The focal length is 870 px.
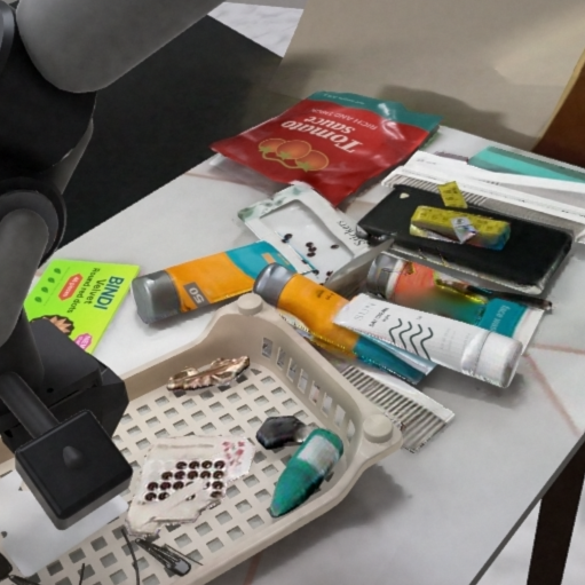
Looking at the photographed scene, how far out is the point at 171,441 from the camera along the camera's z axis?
578 millimetres

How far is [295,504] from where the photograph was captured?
1.698 feet

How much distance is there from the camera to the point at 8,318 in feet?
1.388

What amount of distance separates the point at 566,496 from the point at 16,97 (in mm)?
672

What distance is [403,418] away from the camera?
0.581 m

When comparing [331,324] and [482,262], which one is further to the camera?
[482,262]

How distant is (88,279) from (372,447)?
319 mm

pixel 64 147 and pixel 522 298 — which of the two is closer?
pixel 64 147

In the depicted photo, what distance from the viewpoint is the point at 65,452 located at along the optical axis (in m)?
0.411

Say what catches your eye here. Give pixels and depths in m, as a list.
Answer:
- white sunscreen tube (461, 342): 0.590 m
- beige plastic basket (228, 339): 0.633 m
- red tomato sauce pouch (349, 124): 0.874 m
- black snap clips (5, 569): 0.508 m

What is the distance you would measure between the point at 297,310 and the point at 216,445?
0.124m

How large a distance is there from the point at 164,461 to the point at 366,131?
0.436 meters

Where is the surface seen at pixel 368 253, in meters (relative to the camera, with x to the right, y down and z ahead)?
(0.061, -0.032, 0.706)

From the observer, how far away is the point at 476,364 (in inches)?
23.14

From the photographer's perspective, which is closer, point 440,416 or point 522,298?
point 440,416

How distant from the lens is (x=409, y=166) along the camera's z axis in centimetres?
81.5

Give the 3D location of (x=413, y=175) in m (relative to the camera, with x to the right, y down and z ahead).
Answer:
(0.113, -0.108, 0.808)

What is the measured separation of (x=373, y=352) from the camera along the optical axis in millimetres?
614
